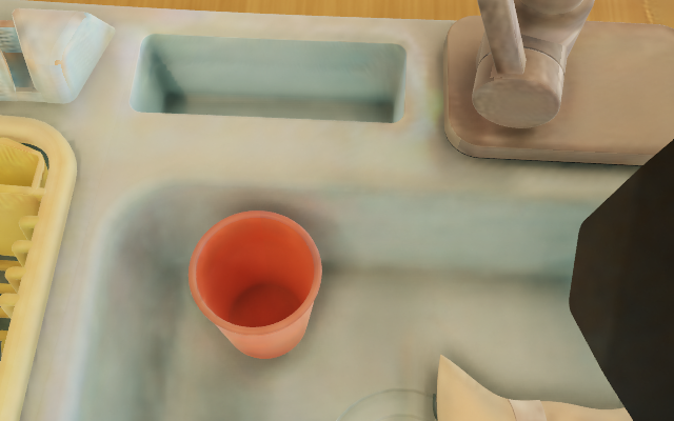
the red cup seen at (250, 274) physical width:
4.7 cm
